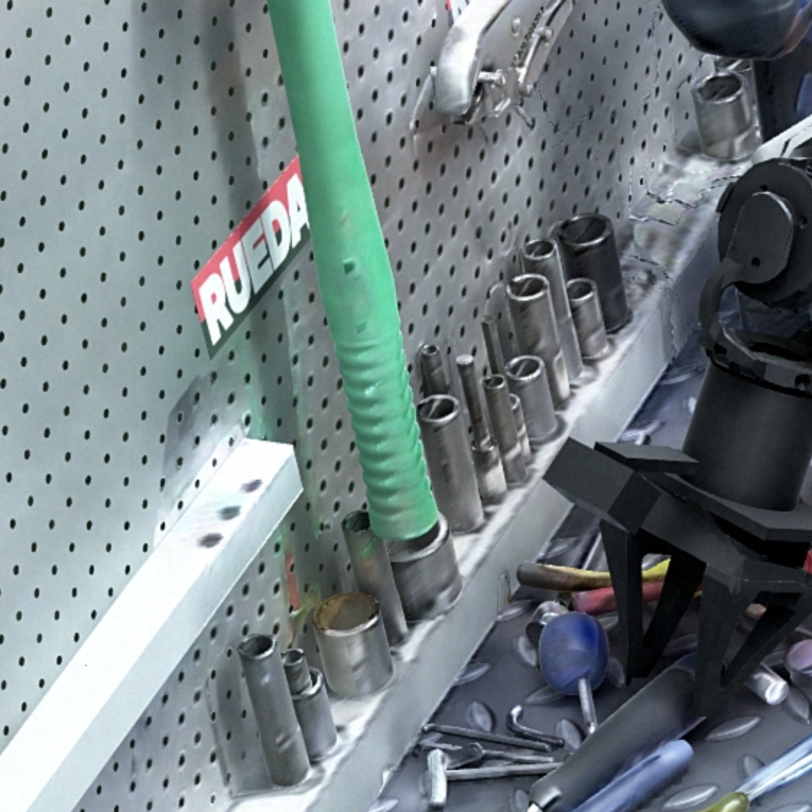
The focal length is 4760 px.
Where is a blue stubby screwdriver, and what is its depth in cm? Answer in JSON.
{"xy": [581, 672], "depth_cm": 218.8}
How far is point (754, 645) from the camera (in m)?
2.145
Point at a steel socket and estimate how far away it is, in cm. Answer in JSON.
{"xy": [499, 413], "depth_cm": 225.6}
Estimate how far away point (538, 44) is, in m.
2.237
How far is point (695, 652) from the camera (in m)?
2.212
